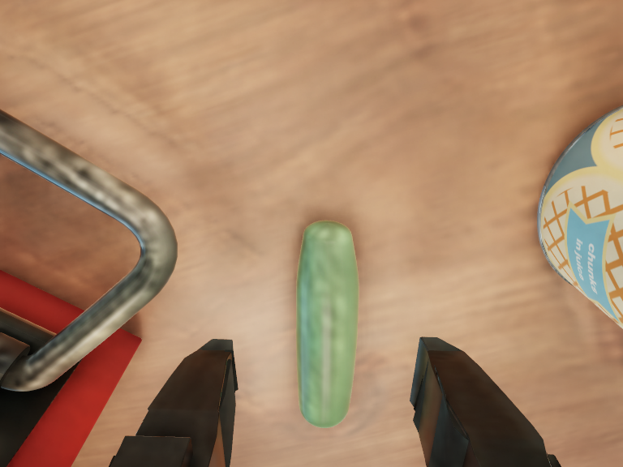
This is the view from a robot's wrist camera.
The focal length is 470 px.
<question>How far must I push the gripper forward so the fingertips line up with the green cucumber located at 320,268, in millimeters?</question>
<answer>approx. 11 mm</answer>
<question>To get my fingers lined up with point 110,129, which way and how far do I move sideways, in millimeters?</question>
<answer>left 63 mm</answer>
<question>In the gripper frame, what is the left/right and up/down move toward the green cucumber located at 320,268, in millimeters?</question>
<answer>left 2 mm and up 26 mm</answer>
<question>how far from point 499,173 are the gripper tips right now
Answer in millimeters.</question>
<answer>approx. 78 mm</answer>
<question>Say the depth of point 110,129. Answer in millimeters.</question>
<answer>approx. 136 mm</answer>
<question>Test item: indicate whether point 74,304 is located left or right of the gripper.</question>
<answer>left</answer>
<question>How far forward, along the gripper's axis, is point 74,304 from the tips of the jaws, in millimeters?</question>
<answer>approx. 28 mm</answer>
